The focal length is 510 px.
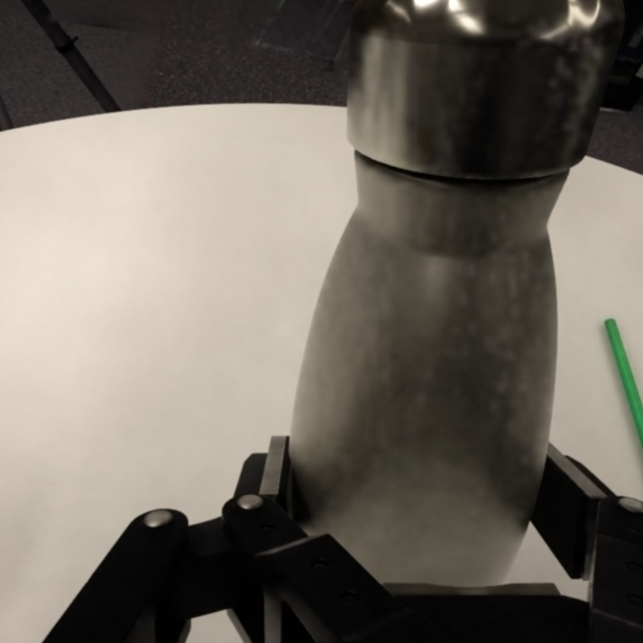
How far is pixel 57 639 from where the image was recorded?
7.6 cm

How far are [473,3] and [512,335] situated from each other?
0.177ft

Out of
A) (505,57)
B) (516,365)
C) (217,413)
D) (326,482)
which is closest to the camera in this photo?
(505,57)

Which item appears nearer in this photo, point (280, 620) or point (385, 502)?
point (280, 620)

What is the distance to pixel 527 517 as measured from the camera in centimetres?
12.5

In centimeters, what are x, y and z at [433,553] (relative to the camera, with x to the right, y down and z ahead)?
(2.5, 5.2, 11.5)

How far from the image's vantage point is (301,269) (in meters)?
0.395

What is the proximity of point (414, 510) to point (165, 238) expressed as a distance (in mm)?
336

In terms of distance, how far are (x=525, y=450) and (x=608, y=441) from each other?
0.271m

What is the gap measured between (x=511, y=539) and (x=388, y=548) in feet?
0.103

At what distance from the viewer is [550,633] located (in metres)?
0.079

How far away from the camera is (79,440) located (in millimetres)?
288

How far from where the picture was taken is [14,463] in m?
0.275

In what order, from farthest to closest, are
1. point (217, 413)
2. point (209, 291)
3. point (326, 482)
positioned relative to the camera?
point (209, 291)
point (217, 413)
point (326, 482)

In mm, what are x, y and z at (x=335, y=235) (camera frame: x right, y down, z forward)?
(12, -71, 425)

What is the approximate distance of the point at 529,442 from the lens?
10.8 centimetres

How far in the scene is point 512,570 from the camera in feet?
0.896

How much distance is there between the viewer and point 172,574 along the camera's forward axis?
9.6 cm

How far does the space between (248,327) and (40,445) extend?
14.1 centimetres

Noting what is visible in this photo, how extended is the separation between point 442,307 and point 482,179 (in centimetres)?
2.2

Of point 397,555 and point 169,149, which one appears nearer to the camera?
point 397,555

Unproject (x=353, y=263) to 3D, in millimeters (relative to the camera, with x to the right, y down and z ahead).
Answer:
(6, -11, 101)

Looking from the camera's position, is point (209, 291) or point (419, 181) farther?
point (209, 291)
